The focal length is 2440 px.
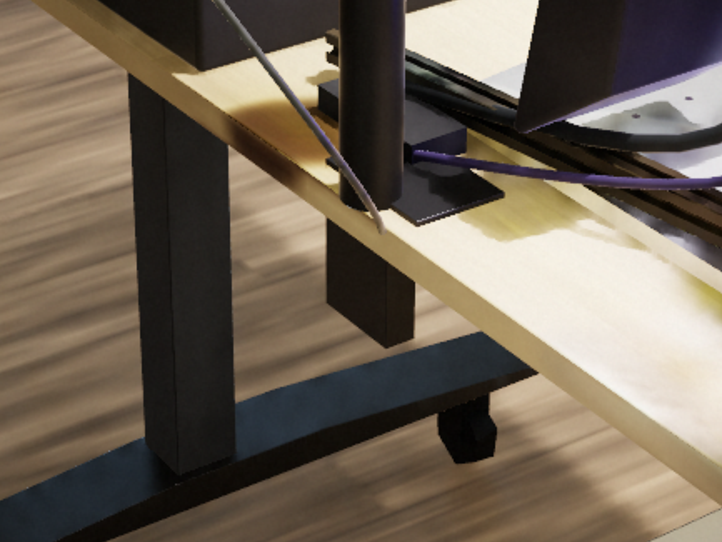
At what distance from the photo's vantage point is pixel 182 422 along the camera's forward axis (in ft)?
7.429

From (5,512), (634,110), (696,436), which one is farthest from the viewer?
(5,512)

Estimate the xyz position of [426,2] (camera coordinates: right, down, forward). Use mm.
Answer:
(41, -170, 1542)

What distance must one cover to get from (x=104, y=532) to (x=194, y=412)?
0.137 meters

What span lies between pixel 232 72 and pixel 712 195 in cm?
33.6

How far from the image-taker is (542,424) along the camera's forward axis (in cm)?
260.5

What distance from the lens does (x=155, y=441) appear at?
7.582 ft

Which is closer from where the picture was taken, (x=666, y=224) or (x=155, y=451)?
(x=666, y=224)

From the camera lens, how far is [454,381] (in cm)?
245.7

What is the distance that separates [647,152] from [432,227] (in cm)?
12.1

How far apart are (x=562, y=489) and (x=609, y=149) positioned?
4.008 feet

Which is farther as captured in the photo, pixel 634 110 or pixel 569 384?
pixel 634 110

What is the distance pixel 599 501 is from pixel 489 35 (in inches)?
41.54

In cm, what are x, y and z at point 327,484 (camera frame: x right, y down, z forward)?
(-3.4, 21.9, 251.1)

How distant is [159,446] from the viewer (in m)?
2.308

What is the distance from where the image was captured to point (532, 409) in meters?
2.629

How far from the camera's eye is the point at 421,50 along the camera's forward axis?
1.496 metres

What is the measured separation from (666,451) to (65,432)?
4.972ft

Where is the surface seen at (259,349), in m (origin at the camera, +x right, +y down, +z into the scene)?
(-0.114, 0.088, 2.732)

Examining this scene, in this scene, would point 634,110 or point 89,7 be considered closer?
point 634,110

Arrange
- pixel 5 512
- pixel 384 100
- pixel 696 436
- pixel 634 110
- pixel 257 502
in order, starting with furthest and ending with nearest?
1. pixel 257 502
2. pixel 5 512
3. pixel 634 110
4. pixel 384 100
5. pixel 696 436

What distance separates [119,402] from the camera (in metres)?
2.640

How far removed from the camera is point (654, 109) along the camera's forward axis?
1.403 metres
